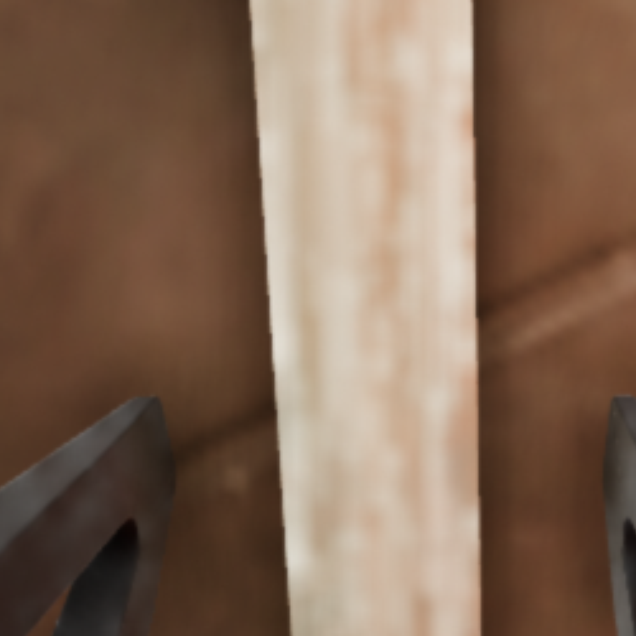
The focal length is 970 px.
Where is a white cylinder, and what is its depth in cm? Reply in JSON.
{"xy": [400, 123], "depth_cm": 9.2}
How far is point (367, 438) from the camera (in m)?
0.101
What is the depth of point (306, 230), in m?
0.096
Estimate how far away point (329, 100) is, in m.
0.091
